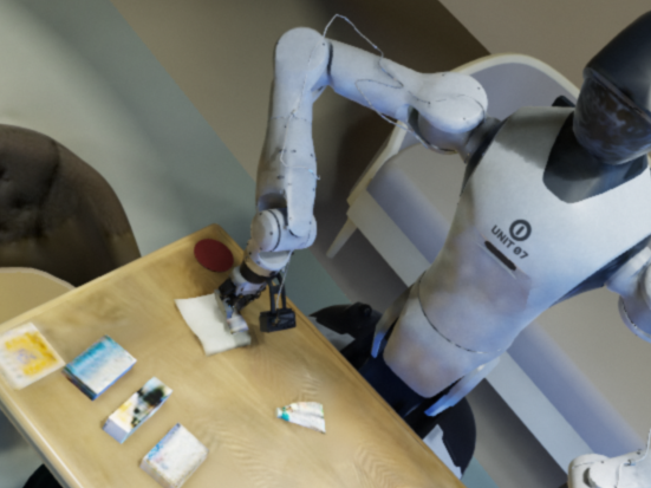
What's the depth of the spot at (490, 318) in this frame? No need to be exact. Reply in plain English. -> About 5 feet.
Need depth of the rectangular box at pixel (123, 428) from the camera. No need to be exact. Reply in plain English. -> Maybe 5 feet.
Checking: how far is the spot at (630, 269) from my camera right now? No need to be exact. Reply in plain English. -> About 5 feet.
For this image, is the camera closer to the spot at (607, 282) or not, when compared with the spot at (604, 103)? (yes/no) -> no
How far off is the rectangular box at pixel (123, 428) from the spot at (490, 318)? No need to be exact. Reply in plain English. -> Estimated: 2 feet.
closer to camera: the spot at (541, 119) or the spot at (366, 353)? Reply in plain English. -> Pretty sure it's the spot at (541, 119).
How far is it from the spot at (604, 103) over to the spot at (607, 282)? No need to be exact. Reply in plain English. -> approx 1 foot
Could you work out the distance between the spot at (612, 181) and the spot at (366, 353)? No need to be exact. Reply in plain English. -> It comes to 4 feet.
